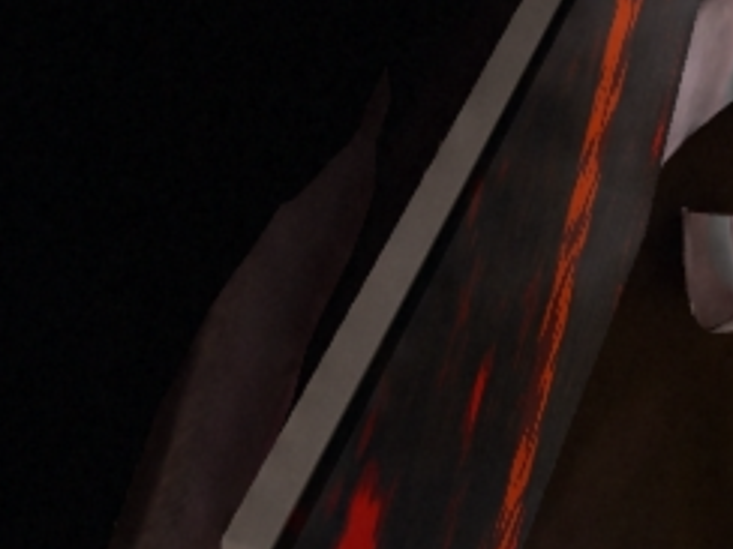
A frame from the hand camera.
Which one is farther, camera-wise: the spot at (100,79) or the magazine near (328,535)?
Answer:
The spot at (100,79)
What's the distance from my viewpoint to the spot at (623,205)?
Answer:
0.287 metres
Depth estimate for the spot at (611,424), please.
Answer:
0.412 metres
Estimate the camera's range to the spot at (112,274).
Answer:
0.207 metres
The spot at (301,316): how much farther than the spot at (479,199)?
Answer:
0.108 metres
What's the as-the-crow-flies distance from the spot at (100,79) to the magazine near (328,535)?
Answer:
0.080 metres
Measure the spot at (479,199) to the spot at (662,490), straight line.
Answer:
0.312 metres
